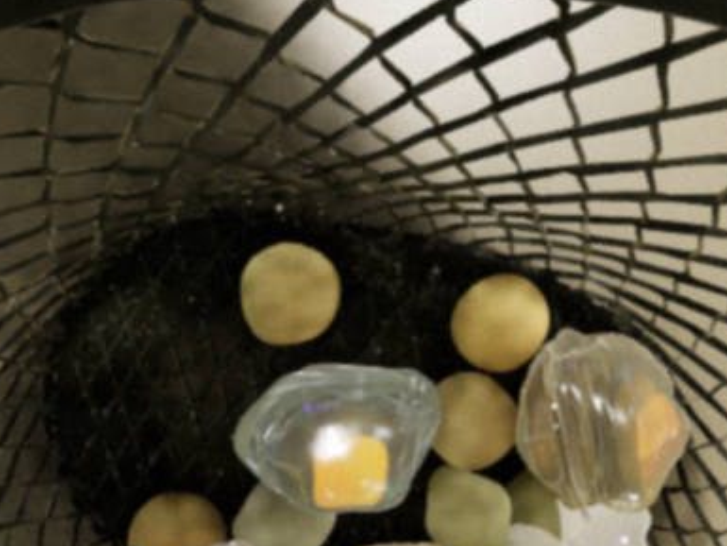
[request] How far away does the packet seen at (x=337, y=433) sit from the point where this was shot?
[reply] The camera is 0.150 metres from the packet seen at (x=337, y=433).
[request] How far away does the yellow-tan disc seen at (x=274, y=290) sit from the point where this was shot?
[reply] The camera is 0.165 metres from the yellow-tan disc seen at (x=274, y=290).
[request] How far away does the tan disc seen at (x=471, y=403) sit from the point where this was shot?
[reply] The camera is 0.166 metres from the tan disc seen at (x=471, y=403).
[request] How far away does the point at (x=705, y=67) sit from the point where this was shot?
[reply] The camera is 0.168 metres from the point at (x=705, y=67).
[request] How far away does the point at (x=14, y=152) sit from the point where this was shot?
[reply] The camera is 0.171 metres from the point at (x=14, y=152).
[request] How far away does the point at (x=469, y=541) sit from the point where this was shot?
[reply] The camera is 0.170 metres from the point at (x=469, y=541).
